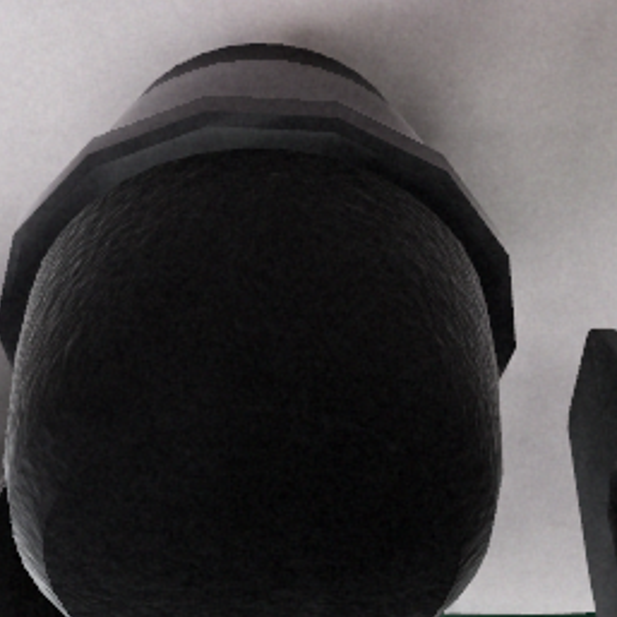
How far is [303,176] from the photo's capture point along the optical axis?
92 millimetres

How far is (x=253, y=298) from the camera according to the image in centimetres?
8.1

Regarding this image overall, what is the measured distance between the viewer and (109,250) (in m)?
0.089

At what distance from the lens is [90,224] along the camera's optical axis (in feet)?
0.312

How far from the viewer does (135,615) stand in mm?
91

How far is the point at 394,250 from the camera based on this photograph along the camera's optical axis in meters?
0.090

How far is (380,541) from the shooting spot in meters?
0.086

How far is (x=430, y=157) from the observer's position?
0.324ft

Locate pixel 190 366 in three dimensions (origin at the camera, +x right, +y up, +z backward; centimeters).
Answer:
(-0.8, -0.4, -7.9)

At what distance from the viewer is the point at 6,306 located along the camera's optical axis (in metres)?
0.106
